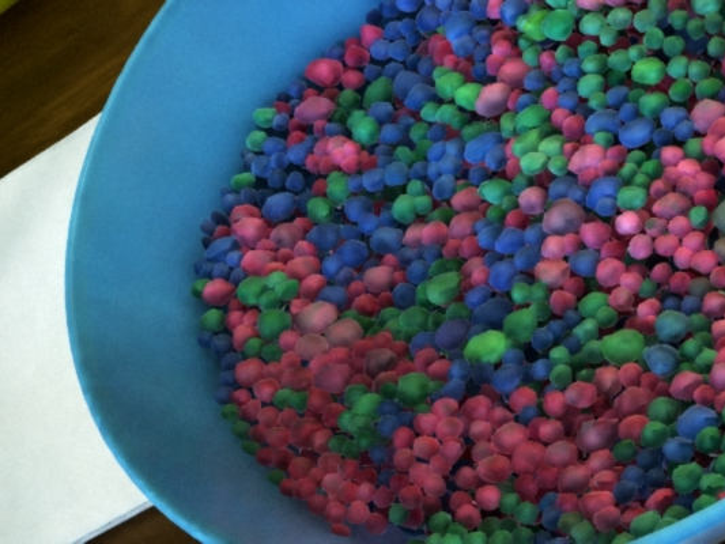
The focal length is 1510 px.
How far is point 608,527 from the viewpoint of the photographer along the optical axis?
23.0 cm

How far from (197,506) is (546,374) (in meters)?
0.062

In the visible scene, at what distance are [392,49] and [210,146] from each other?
1.70 inches

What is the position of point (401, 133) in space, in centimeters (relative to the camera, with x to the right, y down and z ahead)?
(0.8, -2.8, 30.3)

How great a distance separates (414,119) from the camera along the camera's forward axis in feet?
1.012

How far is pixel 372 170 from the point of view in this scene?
298mm

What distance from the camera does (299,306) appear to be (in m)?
0.284

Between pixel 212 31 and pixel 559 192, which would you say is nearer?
pixel 559 192

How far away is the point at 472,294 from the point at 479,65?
0.173 feet

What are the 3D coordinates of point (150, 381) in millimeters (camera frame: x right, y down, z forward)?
(-38, 20, 272)

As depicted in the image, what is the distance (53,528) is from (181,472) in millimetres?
96

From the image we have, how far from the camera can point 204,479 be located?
9.97 inches

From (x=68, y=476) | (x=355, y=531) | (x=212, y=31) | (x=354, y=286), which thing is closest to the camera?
(x=355, y=531)

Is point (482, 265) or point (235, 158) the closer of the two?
point (482, 265)

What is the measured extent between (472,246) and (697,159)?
0.043 metres

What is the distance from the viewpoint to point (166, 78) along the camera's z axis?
306 mm

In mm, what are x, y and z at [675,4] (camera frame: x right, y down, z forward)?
(57, -49, 274)

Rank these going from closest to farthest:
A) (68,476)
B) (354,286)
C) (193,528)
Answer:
(193,528) → (354,286) → (68,476)

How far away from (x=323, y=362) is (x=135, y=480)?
0.148 feet

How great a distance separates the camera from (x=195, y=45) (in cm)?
30.9

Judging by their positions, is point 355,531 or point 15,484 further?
point 15,484

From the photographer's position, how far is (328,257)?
0.291 meters

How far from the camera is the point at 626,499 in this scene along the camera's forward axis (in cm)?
23.4
